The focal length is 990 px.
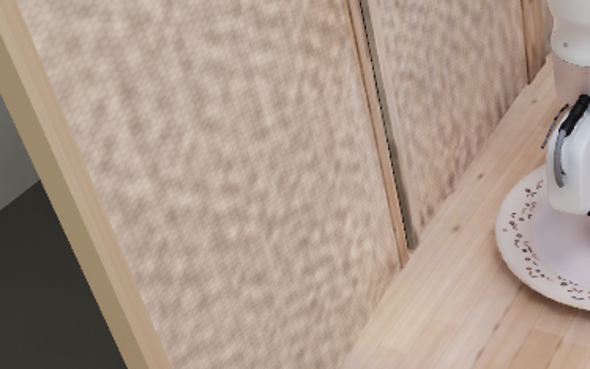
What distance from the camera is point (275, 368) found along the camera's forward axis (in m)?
0.84

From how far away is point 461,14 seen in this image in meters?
1.08

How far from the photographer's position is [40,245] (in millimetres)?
2567

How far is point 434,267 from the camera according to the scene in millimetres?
1050

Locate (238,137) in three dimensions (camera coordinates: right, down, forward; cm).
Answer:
(-4.1, -3.5, 75.0)

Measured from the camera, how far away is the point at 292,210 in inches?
32.84

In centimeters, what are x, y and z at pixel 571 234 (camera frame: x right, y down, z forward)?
(29.4, 5.3, 103.5)

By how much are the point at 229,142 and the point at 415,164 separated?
0.35 metres

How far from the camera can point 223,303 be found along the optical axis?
759 mm

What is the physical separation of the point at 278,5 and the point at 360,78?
0.16 metres

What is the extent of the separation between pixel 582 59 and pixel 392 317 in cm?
33.6

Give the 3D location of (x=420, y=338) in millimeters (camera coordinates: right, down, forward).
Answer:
(123, 152, 972)

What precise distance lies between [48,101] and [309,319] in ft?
1.26

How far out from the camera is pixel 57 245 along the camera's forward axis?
2.55m

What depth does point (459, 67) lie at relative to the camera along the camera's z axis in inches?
43.28

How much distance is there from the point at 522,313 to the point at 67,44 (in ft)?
1.84

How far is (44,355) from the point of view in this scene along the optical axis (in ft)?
7.31
